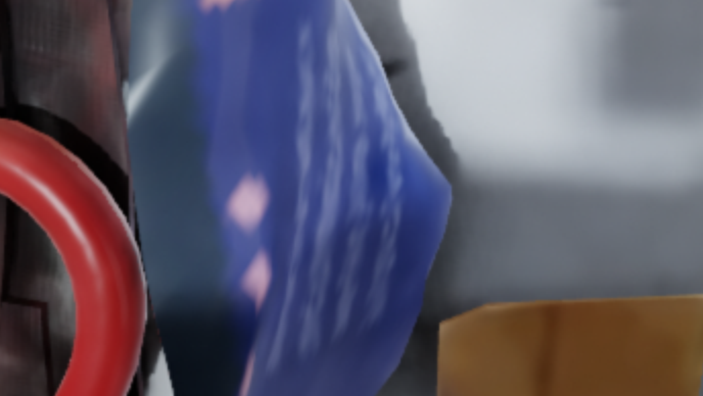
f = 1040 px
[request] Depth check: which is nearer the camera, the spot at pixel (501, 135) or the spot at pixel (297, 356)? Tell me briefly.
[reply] Closer: the spot at pixel (297, 356)
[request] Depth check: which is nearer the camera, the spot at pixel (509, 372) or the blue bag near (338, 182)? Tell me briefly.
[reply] Closer: the blue bag near (338, 182)
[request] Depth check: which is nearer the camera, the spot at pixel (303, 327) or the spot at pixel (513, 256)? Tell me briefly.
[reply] Closer: the spot at pixel (303, 327)
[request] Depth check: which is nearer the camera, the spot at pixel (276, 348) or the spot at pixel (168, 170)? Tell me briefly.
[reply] Closer: the spot at pixel (168, 170)
